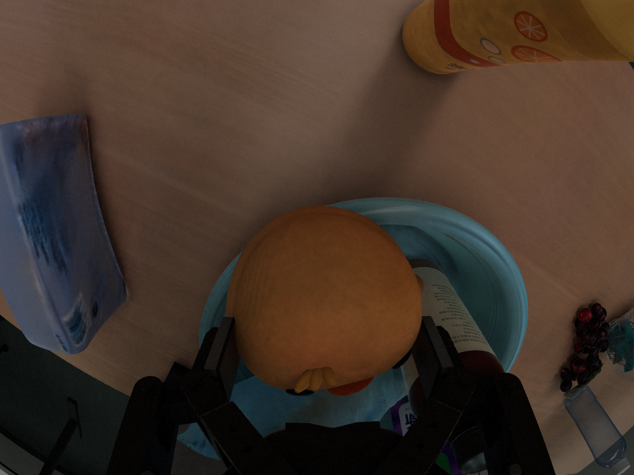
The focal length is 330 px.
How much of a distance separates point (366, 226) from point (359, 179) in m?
0.14

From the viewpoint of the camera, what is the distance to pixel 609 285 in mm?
320

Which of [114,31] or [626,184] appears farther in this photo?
[626,184]

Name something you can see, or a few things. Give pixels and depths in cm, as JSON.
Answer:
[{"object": "clear water bottle", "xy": [594, 432], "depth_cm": 32.0}]

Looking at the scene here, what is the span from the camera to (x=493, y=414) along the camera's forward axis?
0.340ft

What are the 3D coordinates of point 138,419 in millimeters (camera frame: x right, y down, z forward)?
(-61, 62, 89)

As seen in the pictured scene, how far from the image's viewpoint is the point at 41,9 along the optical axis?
189 millimetres

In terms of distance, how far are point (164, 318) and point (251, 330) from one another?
251 mm

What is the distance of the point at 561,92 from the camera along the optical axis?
0.23 meters

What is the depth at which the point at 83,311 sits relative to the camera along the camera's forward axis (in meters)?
0.22

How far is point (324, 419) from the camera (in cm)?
18.6

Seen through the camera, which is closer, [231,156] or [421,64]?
[421,64]

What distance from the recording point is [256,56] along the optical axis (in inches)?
8.96

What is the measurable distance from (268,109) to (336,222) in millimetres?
155

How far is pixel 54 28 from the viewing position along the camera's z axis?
0.20 metres

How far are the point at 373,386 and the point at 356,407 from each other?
2.4 centimetres

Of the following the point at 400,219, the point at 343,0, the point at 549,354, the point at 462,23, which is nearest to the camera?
the point at 462,23

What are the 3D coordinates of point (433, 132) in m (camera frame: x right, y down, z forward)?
(0.096, -0.088, 0.252)
